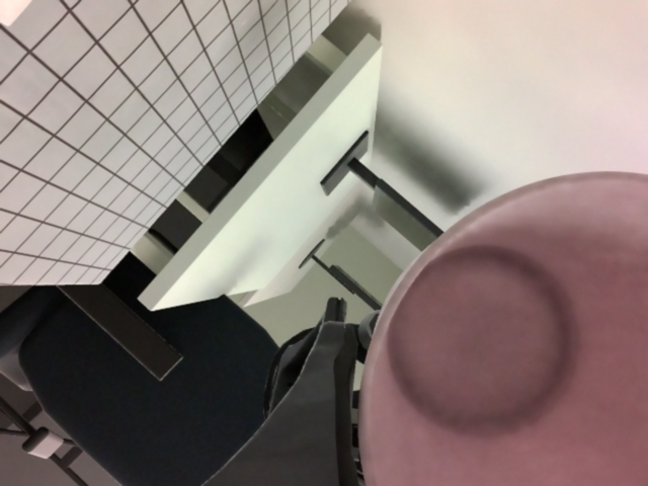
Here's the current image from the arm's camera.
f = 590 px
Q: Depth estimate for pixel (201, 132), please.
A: 74.5 centimetres
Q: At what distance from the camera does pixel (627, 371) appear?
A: 14.3 centimetres
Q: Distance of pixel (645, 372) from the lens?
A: 13.6 centimetres
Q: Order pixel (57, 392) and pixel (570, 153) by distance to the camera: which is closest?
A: pixel (570, 153)
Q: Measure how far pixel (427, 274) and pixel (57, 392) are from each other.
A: 132.9 centimetres
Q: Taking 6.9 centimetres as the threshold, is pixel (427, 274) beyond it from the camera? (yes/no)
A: yes
